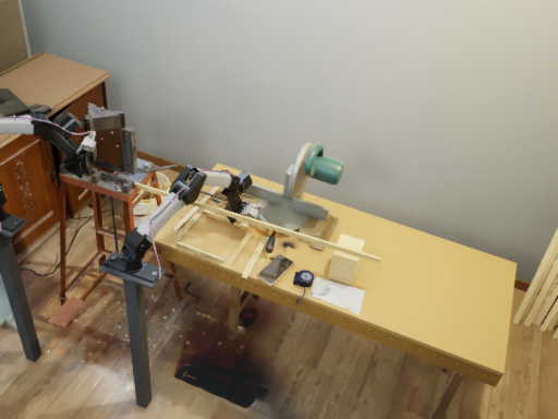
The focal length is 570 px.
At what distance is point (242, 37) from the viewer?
333.3cm

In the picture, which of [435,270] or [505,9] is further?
[505,9]

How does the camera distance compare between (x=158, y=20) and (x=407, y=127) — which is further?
(x=158, y=20)

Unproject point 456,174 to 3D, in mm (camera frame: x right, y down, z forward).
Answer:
(1027, -205, 3303)

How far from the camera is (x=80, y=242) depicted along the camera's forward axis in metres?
3.495

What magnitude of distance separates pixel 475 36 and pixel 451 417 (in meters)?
1.895

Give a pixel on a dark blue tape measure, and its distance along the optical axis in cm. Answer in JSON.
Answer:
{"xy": [300, 277], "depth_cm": 229.5}

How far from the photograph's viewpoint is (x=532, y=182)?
315.4 cm

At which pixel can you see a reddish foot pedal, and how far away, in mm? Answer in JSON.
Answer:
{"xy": [63, 319], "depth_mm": 2542}

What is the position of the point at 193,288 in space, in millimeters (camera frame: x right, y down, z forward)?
(-496, 459, 3306)

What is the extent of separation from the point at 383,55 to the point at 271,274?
144.7 centimetres

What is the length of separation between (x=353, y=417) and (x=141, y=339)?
112.6cm

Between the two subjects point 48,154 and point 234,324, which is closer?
point 234,324

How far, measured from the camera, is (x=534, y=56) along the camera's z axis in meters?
2.778

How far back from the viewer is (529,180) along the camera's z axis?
10.348ft

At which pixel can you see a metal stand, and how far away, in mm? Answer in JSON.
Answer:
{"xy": [92, 176], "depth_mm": 2435}

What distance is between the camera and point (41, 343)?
2918mm

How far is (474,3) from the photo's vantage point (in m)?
2.748

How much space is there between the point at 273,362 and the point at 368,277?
0.879 m

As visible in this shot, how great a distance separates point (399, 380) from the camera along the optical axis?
2969 mm

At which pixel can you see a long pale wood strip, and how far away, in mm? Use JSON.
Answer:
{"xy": [249, 219], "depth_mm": 2349}
